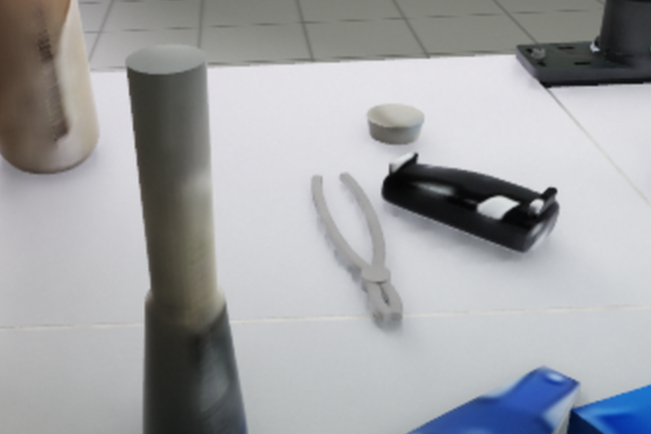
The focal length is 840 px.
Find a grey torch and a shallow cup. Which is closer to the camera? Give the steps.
Grey torch: pixel (186, 317), depth ≈ 34.1 cm
Shallow cup: pixel (386, 122), depth ≈ 67.1 cm
Comparison: 34.1 < 67.1
Answer: grey torch
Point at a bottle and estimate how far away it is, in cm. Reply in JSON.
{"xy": [10, 10], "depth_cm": 59.5}
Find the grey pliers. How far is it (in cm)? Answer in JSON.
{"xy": [374, 284], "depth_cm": 49.3}
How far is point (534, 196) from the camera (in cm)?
53.3
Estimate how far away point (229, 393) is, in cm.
36.2
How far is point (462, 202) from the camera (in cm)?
53.7
